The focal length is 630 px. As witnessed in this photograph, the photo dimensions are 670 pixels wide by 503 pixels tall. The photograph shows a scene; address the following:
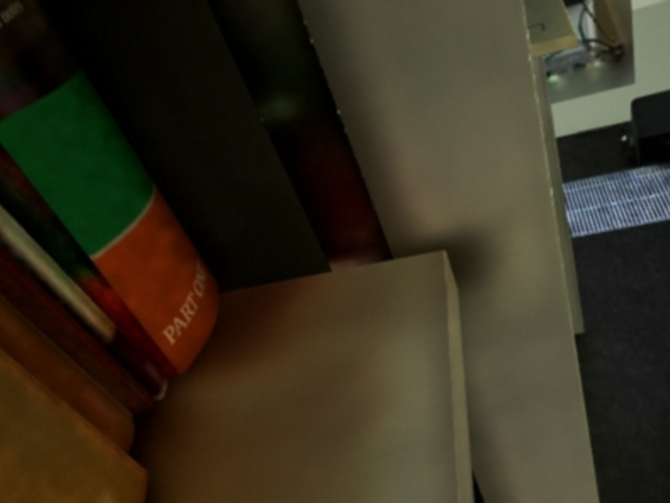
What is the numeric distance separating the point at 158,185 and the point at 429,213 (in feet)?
0.34

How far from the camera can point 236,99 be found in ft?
0.70

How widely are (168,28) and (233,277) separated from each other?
0.11 m

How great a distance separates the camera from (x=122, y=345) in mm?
210

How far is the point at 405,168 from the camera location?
0.22 meters

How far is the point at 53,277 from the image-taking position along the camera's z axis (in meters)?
0.19

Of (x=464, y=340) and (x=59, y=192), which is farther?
(x=464, y=340)

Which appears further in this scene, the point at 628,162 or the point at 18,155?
the point at 628,162

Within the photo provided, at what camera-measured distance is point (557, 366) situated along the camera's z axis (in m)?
0.28

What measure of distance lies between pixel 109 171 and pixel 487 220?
13.4 cm

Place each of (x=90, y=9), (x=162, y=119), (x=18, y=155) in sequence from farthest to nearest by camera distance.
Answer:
(x=162, y=119)
(x=90, y=9)
(x=18, y=155)

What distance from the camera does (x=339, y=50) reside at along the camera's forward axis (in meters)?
0.20

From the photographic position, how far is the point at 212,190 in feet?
0.78

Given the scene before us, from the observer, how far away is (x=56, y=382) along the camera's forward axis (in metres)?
0.19

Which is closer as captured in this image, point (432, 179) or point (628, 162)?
point (432, 179)

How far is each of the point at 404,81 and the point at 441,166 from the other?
0.04 metres

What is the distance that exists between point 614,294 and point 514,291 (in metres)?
1.71

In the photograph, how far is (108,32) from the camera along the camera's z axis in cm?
20.1

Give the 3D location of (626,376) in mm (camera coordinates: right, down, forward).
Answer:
(747, 321, 1589)

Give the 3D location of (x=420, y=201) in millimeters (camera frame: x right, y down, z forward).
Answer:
(32, -18, 232)

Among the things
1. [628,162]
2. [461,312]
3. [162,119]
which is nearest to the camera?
[162,119]

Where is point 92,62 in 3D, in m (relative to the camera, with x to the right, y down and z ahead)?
(-0.080, -0.062, 0.209)

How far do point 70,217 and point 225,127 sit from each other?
0.06 meters
